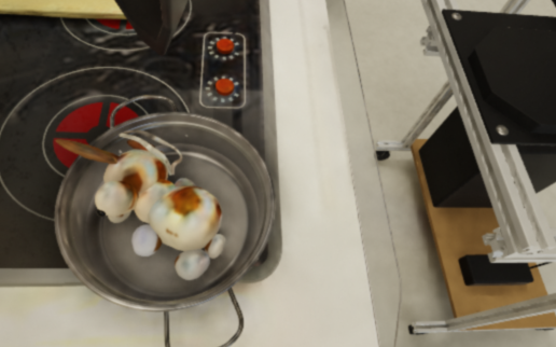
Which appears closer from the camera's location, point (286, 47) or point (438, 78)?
point (286, 47)

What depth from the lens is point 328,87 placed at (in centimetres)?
26.7

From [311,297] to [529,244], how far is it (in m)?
0.148

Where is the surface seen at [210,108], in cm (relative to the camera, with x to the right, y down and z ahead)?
(-4.3, -4.1, 24.1)

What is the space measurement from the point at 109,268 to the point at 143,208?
0.040 meters

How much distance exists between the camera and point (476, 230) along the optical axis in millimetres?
903

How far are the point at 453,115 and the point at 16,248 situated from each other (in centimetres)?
83.8

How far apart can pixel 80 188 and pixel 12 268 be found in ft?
0.166

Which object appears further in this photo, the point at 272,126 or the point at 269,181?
the point at 272,126

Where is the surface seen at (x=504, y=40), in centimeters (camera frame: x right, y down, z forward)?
(18.5, -10.9, 31.3)

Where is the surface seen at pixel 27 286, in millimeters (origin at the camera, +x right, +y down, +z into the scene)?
(-120, 54, 183)

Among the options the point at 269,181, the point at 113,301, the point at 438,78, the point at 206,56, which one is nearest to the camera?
the point at 113,301

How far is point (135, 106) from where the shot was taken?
0.234 m

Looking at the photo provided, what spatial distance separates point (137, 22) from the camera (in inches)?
6.05

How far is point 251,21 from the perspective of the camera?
282 mm

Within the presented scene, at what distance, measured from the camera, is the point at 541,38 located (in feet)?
1.049

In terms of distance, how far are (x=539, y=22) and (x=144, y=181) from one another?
1.221ft

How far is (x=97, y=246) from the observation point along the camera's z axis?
0.626 ft

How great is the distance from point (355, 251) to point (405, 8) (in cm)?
140.7

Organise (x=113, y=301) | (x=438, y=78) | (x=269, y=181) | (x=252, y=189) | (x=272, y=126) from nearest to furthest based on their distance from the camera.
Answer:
(x=113, y=301) < (x=269, y=181) < (x=252, y=189) < (x=272, y=126) < (x=438, y=78)

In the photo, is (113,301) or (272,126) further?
(272,126)

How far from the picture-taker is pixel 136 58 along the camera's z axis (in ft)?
0.826

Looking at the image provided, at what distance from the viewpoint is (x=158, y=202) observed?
0.567 feet
